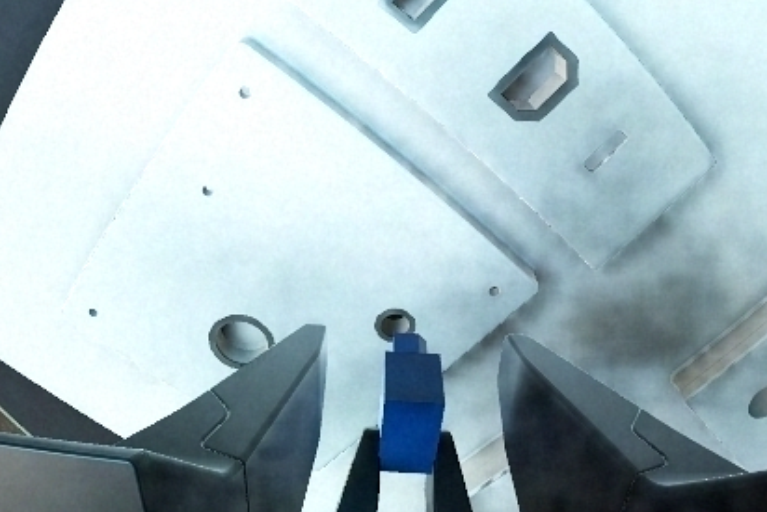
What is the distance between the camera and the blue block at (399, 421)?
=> Approx. 122 millimeters.
